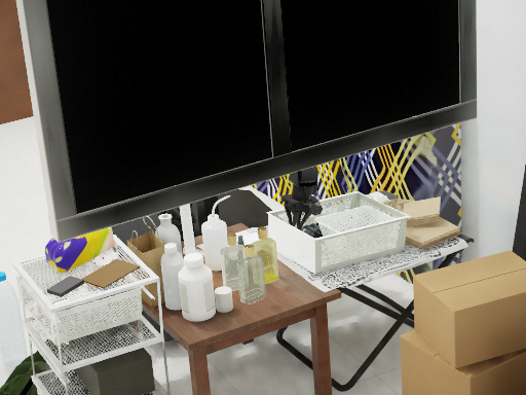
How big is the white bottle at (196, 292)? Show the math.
Actual span: about 15.7 cm
Edge pixels: (194, 267), (200, 320)
Apparent span = sqrt((200 - 194)^2 + (320 - 267)^2) = 53 px
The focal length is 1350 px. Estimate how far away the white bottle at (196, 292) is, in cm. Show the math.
Distance = focal length * actual span / apparent span = 1350 * 15.7 / 53 = 399.9 cm
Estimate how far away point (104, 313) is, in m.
3.74
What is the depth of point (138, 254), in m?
3.85
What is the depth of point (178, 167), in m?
2.90
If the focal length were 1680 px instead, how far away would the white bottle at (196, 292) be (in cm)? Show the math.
Distance = focal length * actual span / apparent span = 1680 * 15.7 / 53 = 497.7 cm
